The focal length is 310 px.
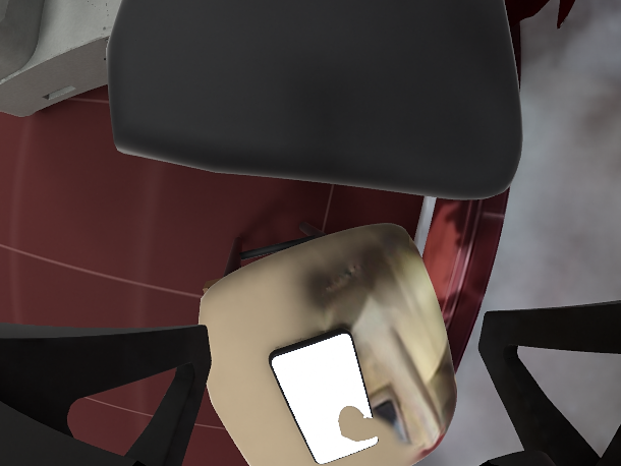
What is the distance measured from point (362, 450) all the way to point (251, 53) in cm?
39.2

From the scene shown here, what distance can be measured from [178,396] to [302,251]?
202 mm

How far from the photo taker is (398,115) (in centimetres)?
22.3

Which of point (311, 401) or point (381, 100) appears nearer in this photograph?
point (381, 100)

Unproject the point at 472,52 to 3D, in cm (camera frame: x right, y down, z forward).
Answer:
(15.4, -17.3, 22.8)

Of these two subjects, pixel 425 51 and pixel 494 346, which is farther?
pixel 425 51

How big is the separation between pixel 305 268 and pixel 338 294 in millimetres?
36

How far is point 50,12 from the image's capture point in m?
0.289

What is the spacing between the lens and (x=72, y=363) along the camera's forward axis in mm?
32

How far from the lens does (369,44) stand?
209mm

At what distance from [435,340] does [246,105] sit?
0.907 feet

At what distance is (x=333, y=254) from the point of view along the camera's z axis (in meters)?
0.261

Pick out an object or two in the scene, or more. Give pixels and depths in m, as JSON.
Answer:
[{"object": "beige cushion", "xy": [409, 422], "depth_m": 0.284}, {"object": "smartphone", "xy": [324, 362], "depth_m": 0.246}]

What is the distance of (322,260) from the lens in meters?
0.258

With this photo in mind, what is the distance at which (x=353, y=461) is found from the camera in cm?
27.8

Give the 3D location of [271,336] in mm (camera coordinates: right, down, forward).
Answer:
(-33, 87, 246)

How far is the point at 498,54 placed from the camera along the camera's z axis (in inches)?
9.25

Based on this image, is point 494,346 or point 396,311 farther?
point 396,311
